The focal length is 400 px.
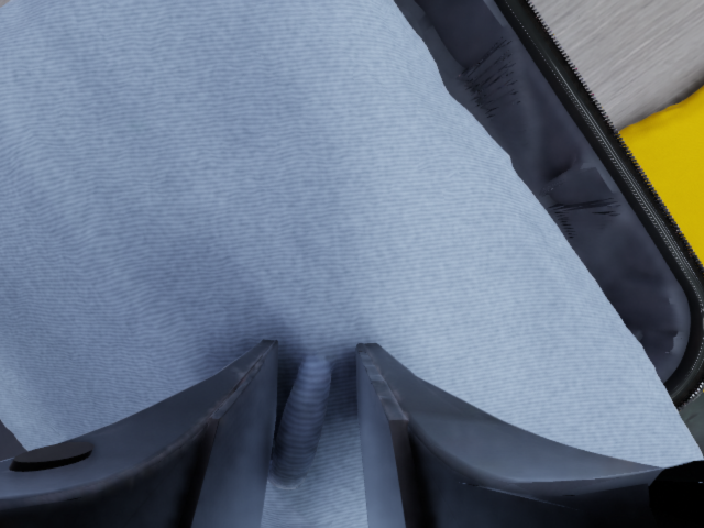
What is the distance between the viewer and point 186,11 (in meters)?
0.107

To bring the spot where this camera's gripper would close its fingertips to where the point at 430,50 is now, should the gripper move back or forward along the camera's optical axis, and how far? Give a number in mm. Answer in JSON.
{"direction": "forward", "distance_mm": 229}

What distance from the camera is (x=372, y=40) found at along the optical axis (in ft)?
0.367

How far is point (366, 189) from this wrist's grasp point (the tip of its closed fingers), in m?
0.041

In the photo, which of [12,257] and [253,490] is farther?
[12,257]

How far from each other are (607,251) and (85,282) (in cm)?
35.0

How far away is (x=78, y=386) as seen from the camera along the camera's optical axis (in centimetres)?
12.8

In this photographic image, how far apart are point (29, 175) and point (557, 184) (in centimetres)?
33.0

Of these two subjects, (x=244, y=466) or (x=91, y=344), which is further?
(x=91, y=344)

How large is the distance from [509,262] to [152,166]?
10.5 centimetres

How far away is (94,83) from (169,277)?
5.7 centimetres

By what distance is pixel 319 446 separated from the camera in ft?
0.349

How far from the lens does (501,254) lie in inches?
4.64

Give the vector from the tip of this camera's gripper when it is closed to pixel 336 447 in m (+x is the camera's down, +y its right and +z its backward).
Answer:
(0.031, 0.004, 0.001)

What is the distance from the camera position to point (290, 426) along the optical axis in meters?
0.091

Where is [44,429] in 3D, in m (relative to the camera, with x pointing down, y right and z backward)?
(0.062, -0.115, -0.144)

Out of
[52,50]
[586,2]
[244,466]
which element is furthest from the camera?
[586,2]

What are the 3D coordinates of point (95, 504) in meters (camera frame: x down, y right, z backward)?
(0.017, -0.018, -0.028)

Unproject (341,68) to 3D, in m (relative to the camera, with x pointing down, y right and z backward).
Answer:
(-0.054, -0.003, -0.109)

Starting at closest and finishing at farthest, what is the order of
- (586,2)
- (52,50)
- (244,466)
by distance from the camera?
1. (244,466)
2. (52,50)
3. (586,2)

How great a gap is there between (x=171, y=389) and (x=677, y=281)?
32.3cm

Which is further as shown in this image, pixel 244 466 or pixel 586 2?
pixel 586 2

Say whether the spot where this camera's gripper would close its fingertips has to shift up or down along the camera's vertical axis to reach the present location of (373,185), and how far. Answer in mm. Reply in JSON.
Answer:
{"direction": "up", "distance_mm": 41}

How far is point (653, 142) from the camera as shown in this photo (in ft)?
1.134

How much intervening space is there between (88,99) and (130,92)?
0.039 feet

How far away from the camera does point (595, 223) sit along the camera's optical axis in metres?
0.306

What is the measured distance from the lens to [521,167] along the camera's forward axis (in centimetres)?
33.9
